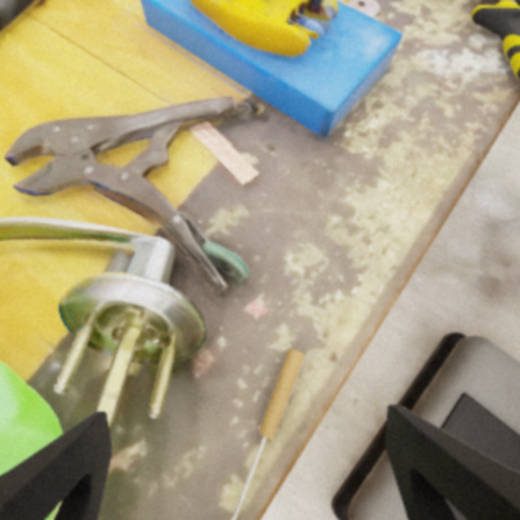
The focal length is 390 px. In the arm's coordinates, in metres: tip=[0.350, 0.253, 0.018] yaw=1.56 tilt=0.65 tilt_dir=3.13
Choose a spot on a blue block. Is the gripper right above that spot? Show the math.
Blue block: at (358, 51)
Where the gripper would land: (245, 408)
Offset right in the picture ~ 0.082 m
Offset up in the picture ~ 0.208 m
Picture right, in the arm's axes = (cos(yaw), sin(yaw)) = (cos(1.56), sin(1.56)) = (0.011, 1.000)
Picture up, in the arm's axes = (-sin(yaw), cos(yaw)) = (-1.000, 0.011)
Move = offset right * picture right + offset up * picture up = 0.082 * (0.011, 1.000) + 0.208 * (-1.000, 0.011) = (-0.207, 0.084) m
New position = tip + move = (0.350, 0.253) + (-0.207, 0.084) = (0.143, 0.337) m
Length of the move = sqrt((-0.207)**2 + 0.084**2) = 0.223 m
Lined up (within 0.02 m)? 0.223 >= 0.02, so no
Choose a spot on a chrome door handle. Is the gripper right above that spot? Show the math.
Chrome door handle: at (136, 330)
Where the gripper would land: (245, 408)
Offset right in the picture ~ -0.048 m
Offset up in the picture ~ 0.035 m
Picture right, in the arm's axes = (cos(yaw), sin(yaw)) = (cos(1.56), sin(1.56)) = (0.011, 1.000)
Picture up, in the arm's axes = (-sin(yaw), cos(yaw)) = (-1.000, 0.011)
Move = offset right * picture right + offset up * picture up = -0.048 * (0.011, 1.000) + 0.035 * (-1.000, 0.011) = (-0.036, -0.048) m
New position = tip + move = (0.350, 0.253) + (-0.036, -0.048) = (0.314, 0.205) m
Length of the move = sqrt((-0.036)**2 + (-0.048)**2) = 0.060 m
Lined up (within 0.02 m)? 0.060 >= 0.02, so no
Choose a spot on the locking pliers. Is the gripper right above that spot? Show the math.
Locking pliers: at (64, 168)
Where the gripper would land: (245, 408)
Offset right in the picture ~ -0.110 m
Offset up in the picture ~ 0.143 m
Picture right, in the arm's axes = (cos(yaw), sin(yaw)) = (cos(1.56), sin(1.56)) = (0.011, 1.000)
Picture up, in the arm's axes = (-sin(yaw), cos(yaw)) = (-1.000, 0.011)
Move = offset right * picture right + offset up * picture up = -0.110 * (0.011, 1.000) + 0.143 * (-1.000, 0.011) = (-0.144, -0.108) m
New position = tip + move = (0.350, 0.253) + (-0.144, -0.108) = (0.206, 0.145) m
Length of the move = sqrt((-0.144)**2 + (-0.108)**2) = 0.180 m
Lined up (within 0.02 m)? 0.180 >= 0.02, so no
